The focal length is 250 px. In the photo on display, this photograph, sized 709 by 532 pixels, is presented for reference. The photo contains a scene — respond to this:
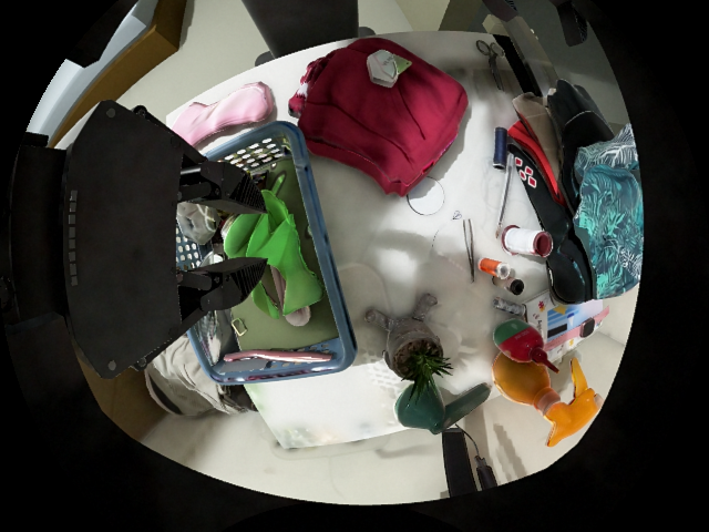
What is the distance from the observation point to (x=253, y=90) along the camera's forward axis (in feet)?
0.885

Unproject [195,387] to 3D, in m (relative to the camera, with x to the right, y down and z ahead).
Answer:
(-0.379, 0.289, 0.448)

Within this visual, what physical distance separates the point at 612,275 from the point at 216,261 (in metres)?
0.523

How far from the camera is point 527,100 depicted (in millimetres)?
235

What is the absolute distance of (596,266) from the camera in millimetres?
196

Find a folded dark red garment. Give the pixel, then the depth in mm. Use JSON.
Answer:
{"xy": [363, 114], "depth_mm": 257}

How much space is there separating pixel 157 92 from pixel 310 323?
5.475 ft

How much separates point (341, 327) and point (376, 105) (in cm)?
26.3

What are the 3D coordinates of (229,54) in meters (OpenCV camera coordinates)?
(-0.656, -1.111, 0.829)

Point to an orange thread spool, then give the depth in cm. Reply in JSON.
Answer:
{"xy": [494, 270], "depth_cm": 26.5}

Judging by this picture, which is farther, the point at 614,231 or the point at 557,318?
the point at 557,318

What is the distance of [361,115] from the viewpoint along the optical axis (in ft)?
0.844

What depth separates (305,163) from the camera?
0.232 m

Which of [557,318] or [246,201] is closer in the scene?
[246,201]

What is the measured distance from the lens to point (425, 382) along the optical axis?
0.759ft

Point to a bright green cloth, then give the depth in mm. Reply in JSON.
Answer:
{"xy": [306, 284], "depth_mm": 268}

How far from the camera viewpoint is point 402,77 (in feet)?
0.812

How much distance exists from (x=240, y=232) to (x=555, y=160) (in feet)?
1.373

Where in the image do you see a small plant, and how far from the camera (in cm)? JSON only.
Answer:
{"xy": [406, 345], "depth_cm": 27.1}

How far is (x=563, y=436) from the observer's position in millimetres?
153
